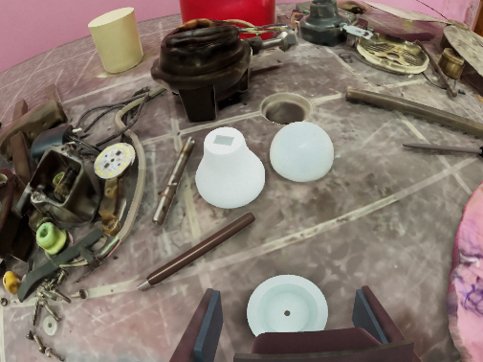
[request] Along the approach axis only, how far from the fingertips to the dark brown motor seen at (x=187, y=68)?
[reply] 124 millimetres along the approach axis.
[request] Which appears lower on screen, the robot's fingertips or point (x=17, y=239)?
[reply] In the picture, the robot's fingertips appear lower than point (x=17, y=239).
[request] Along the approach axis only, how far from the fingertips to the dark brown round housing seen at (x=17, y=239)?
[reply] 38 millimetres along the approach axis.
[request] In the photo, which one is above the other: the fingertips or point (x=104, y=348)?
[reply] The fingertips appear above point (x=104, y=348) in the photo.
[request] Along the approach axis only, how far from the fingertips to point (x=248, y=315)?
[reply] 23 millimetres along the approach axis.
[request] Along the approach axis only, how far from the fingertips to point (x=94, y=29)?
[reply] 203 millimetres along the approach axis.
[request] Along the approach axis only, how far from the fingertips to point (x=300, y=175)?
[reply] 103 millimetres along the approach axis.
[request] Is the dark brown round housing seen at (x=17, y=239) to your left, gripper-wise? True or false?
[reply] True.
